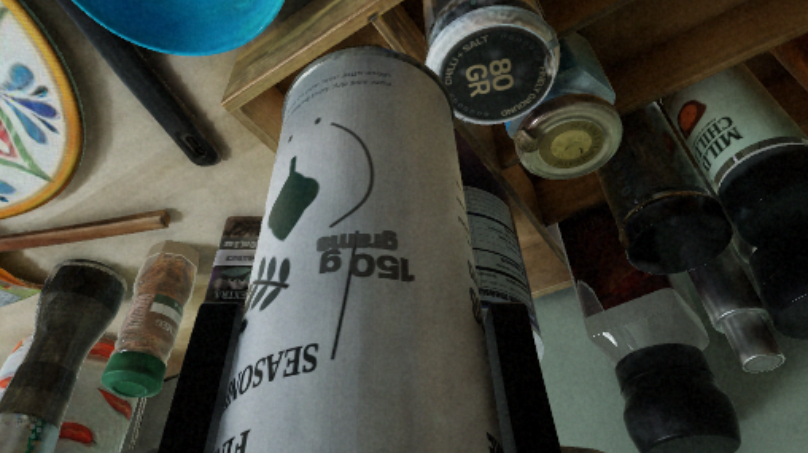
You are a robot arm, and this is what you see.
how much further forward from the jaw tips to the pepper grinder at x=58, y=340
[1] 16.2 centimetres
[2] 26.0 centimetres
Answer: 1
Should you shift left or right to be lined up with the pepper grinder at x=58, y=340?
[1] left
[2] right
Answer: 1
